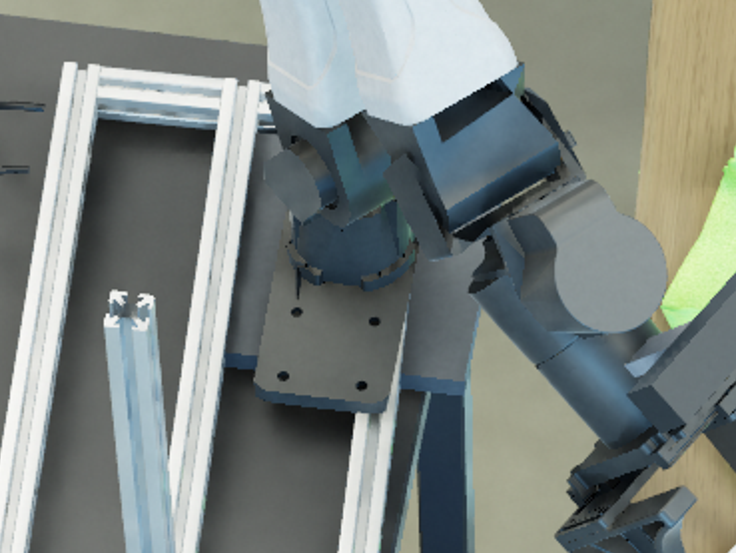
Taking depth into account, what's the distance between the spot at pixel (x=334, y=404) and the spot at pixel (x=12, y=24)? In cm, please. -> It comes to 32 cm.
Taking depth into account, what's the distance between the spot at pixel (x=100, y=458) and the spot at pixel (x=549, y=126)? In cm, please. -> It comes to 32 cm.
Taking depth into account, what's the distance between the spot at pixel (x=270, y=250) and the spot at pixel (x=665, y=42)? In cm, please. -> It comes to 25 cm.
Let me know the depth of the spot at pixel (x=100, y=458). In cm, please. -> 335 cm, roughly.
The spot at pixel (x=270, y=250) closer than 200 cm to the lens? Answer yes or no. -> no
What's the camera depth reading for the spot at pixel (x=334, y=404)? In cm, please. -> Estimated at 333 cm.
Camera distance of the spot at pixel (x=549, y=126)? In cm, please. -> Somewhere near 318 cm.
